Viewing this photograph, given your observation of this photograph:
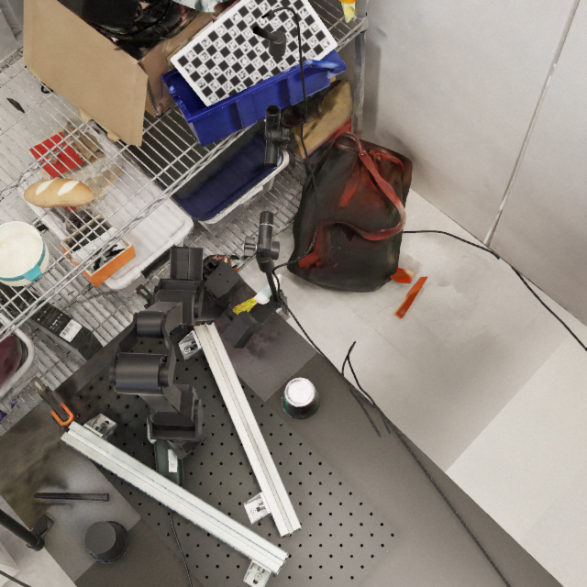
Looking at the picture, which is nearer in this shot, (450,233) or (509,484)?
(509,484)

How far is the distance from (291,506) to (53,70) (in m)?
1.093

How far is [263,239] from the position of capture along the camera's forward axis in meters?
1.552

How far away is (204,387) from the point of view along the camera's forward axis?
1709 mm

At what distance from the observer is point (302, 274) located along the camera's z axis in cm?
245.5

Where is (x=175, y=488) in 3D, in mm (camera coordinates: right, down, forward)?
(-206, 341, 1591)

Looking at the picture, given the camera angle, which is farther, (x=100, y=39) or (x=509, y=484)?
(x=509, y=484)

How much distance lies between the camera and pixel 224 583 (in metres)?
1.567

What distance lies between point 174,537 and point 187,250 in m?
0.498

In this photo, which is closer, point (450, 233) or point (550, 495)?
point (550, 495)

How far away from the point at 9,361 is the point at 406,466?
107.5 cm

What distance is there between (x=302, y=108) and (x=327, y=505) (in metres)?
1.220

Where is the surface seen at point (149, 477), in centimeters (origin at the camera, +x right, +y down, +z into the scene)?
(-25.3, 32.4, 160.0)

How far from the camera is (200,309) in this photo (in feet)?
4.961

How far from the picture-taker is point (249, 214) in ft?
8.911

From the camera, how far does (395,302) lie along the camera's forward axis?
2.585 m

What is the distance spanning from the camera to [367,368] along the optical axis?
2513 millimetres

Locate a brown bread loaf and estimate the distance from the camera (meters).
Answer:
(46, 190), 1.874 meters
